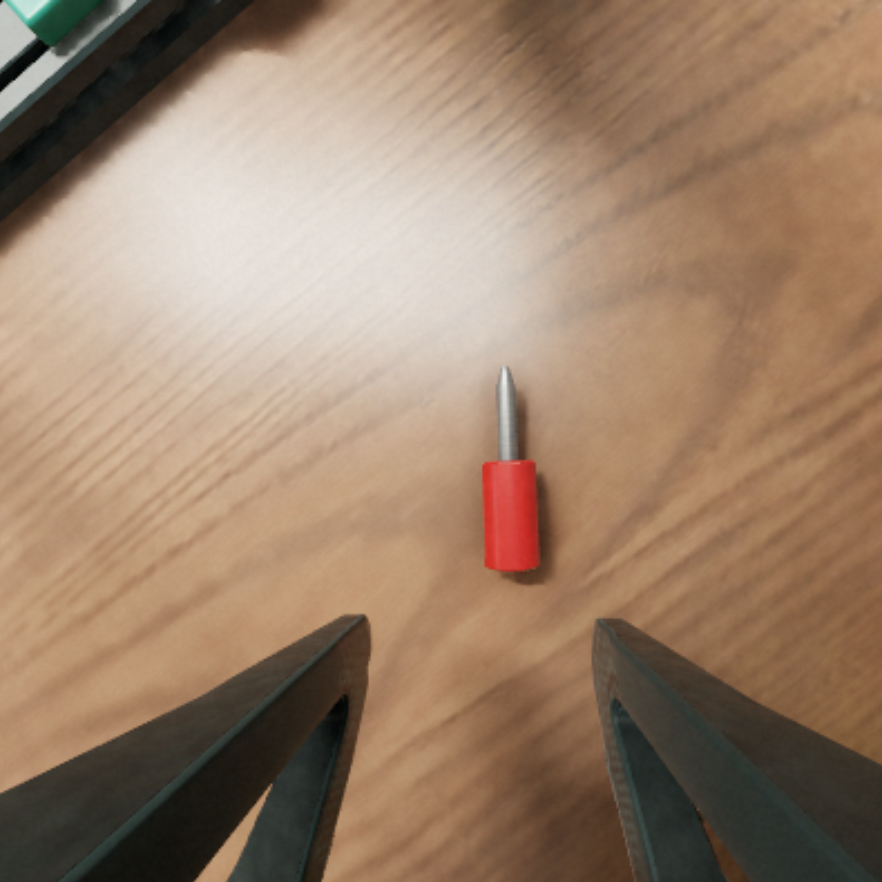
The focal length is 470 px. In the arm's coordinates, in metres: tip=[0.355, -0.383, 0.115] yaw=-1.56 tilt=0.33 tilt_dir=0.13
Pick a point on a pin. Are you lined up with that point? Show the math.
Pin: at (510, 481)
Where the gripper would land: (485, 576)
Offset right in the image: about 0.006 m
Offset up in the image: about 0.030 m
Image right, in the arm's axes = (cos(yaw), sin(yaw)) = (cos(-1.56), sin(-1.56)) = (0.011, -1.000)
Image up, in the arm's axes = (-sin(yaw), cos(yaw)) = (1.000, 0.011)
Move = offset right * image right + offset up * image up = 0.006 * (0.011, -1.000) + 0.030 * (1.000, 0.011) = (0.030, -0.006) m
Goal = tip + move = (0.355, -0.383) + (0.030, -0.006) = (0.385, -0.389) m
Distance to move = sqrt(0.030^2 + (-0.006)^2) = 0.031 m
Lined up (within 0.02 m)? 0.031 >= 0.02, so no
